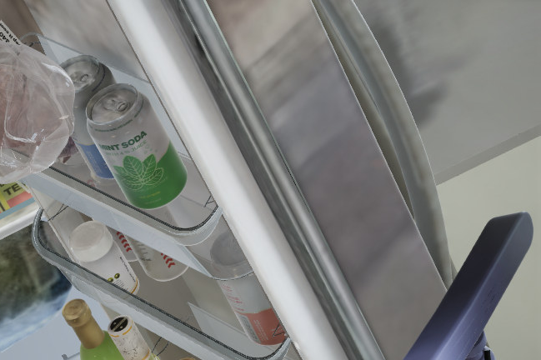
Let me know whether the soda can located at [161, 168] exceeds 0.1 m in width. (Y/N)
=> N
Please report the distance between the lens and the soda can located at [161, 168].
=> 2.43 m
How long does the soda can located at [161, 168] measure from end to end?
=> 0.13 m
